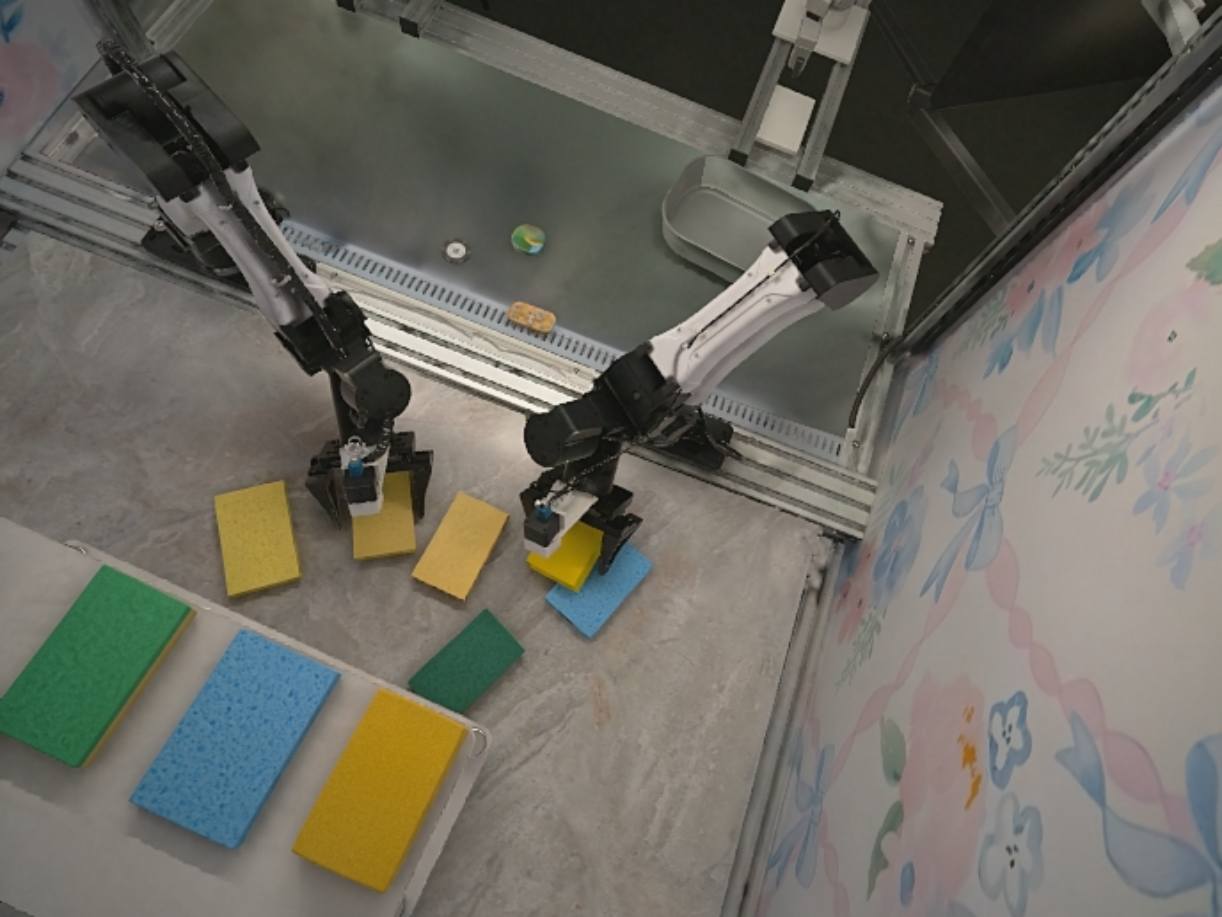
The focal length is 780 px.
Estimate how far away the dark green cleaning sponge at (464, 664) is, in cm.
90.1
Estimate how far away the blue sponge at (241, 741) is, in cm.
53.8
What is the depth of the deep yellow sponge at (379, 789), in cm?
53.0
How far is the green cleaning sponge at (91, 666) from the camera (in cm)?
51.3
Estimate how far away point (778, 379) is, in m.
1.116
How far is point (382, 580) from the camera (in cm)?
92.4
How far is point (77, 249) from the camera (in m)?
1.005
